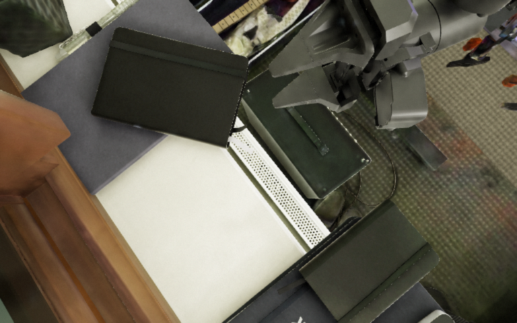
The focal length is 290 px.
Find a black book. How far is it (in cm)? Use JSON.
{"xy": [147, 89], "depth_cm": 29.7}
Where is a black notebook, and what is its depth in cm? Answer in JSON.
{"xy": [361, 276], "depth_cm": 25.8}
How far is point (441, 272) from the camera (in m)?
1.298
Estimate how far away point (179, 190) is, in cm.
31.1
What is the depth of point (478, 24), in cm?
26.9
